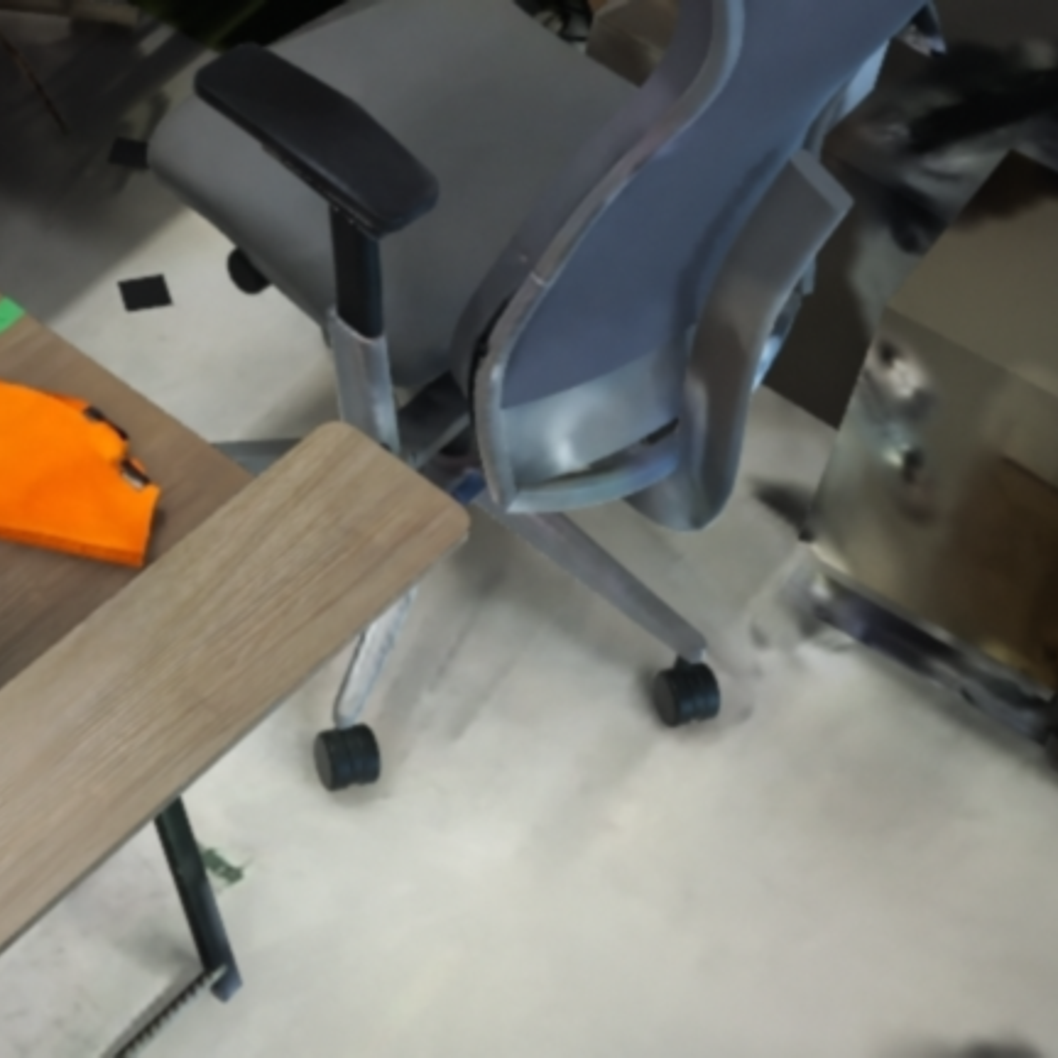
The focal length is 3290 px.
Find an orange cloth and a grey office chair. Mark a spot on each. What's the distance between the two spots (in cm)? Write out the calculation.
Orange cloth: pixel (52, 468), depth ≈ 269.9 cm
Grey office chair: pixel (662, 273), depth ≈ 303.4 cm
Difference in the image plane ≈ 57.1 cm
Depth difference = 303.4 - 269.9 = 33.5 cm
Straight-line distance = √(difference in the image plane² + depth difference²) = √(57.1² + 33.5²) = 66.2 cm
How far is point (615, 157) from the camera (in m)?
2.784
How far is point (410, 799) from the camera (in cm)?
339.0
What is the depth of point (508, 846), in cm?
336.7
